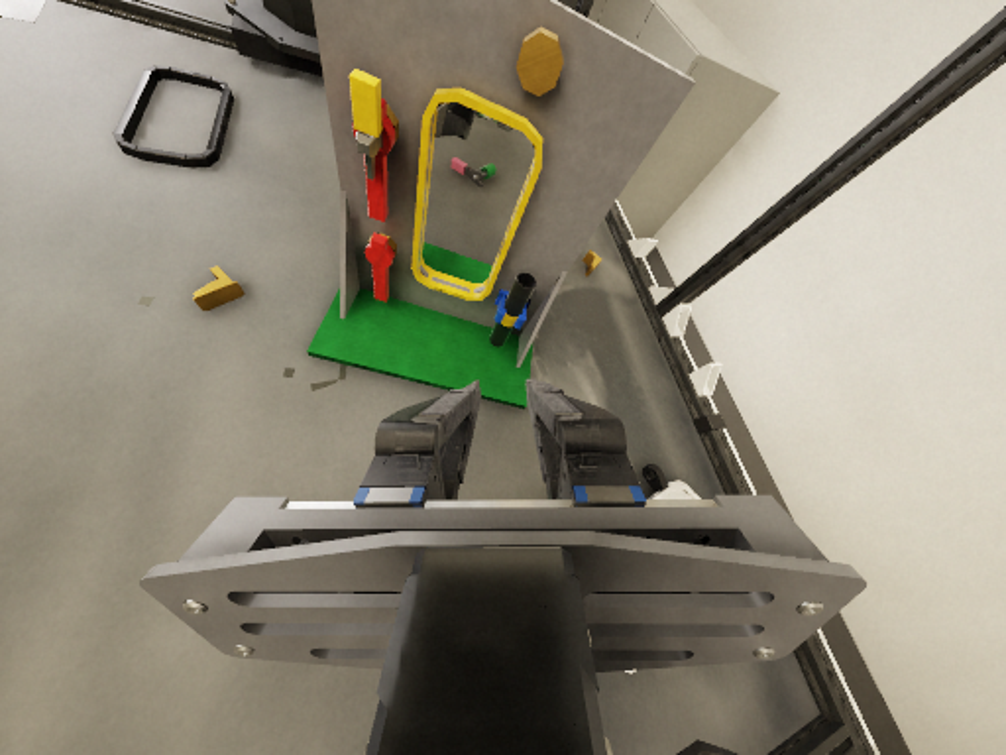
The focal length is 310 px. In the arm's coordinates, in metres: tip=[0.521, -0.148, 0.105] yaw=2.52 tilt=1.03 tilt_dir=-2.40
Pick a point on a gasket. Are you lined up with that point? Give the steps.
Gasket: at (124, 134)
Going straight down, the gripper lands at: (460, 443)
Error right in the image ≈ -0.341 m
Error up in the image ≈ 0.269 m
Image right, in the arm's axes = (cos(yaw), sin(yaw)) = (cos(2.52), sin(2.52)) = (-0.813, 0.582)
Image up, in the arm's axes = (-sin(yaw), cos(yaw)) = (-0.582, -0.813)
Move = error right × image right + error up × image up = -0.341 × (-0.813, 0.582) + 0.269 × (-0.582, -0.813) = (0.121, -0.417) m
Goal = tip + move = (0.521, -0.148) + (0.121, -0.417) = (0.642, -0.565) m
Length of the move = √(0.121² + (-0.417)²) = 0.434 m
Lined up (within 0.02 m)? 0.434 ≥ 0.02, so no
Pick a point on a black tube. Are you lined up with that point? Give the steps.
Black tube: at (517, 293)
Going straight down, the gripper lands at: (460, 443)
Error right in the image ≈ 0.024 m
Error up in the image ≈ 0.104 m
Image right, in the arm's axes = (cos(yaw), sin(yaw)) = (cos(2.52), sin(2.52)) = (-0.813, 0.582)
Image up, in the arm's axes = (-sin(yaw), cos(yaw)) = (-0.582, -0.813)
Move = error right × image right + error up × image up = 0.024 × (-0.813, 0.582) + 0.104 × (-0.582, -0.813) = (-0.080, -0.071) m
Goal = tip + move = (0.521, -0.148) + (-0.080, -0.071) = (0.441, -0.219) m
Length of the move = √((-0.080)² + (-0.071)²) = 0.107 m
Lined up (within 0.02 m)? 0.107 ≥ 0.02, so no
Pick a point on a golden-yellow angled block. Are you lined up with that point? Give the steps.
Golden-yellow angled block: at (230, 290)
Going straight down, the gripper lands at: (460, 443)
Error right in the image ≈ -0.203 m
Error up in the image ≈ 0.112 m
Image right, in the arm's axes = (cos(yaw), sin(yaw)) = (cos(2.52), sin(2.52)) = (-0.813, 0.582)
Image up, in the arm's axes = (-sin(yaw), cos(yaw)) = (-0.582, -0.813)
Move = error right × image right + error up × image up = -0.203 × (-0.813, 0.582) + 0.112 × (-0.582, -0.813) = (0.100, -0.209) m
Goal = tip + move = (0.521, -0.148) + (0.100, -0.209) = (0.621, -0.357) m
Length of the move = √(0.100² + (-0.209)²) = 0.232 m
Lined up (within 0.02 m)? 0.232 ≥ 0.02, so no
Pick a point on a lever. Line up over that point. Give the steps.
Lever: at (380, 205)
Going straight down, the gripper lands at: (460, 443)
Error right in the image ≈ -0.084 m
Error up in the image ≈ 0.124 m
Image right, in the arm's axes = (cos(yaw), sin(yaw)) = (cos(2.52), sin(2.52)) = (-0.813, 0.582)
Image up, in the arm's axes = (-sin(yaw), cos(yaw)) = (-0.582, -0.813)
Move = error right × image right + error up × image up = -0.084 × (-0.813, 0.582) + 0.124 × (-0.582, -0.813) = (-0.004, -0.150) m
Goal = tip + move = (0.521, -0.148) + (-0.004, -0.150) = (0.517, -0.298) m
Length of the move = √((-0.004)² + (-0.150)²) = 0.150 m
Lined up before moving (within 0.02 m)? 0.150 ≥ 0.02, so no
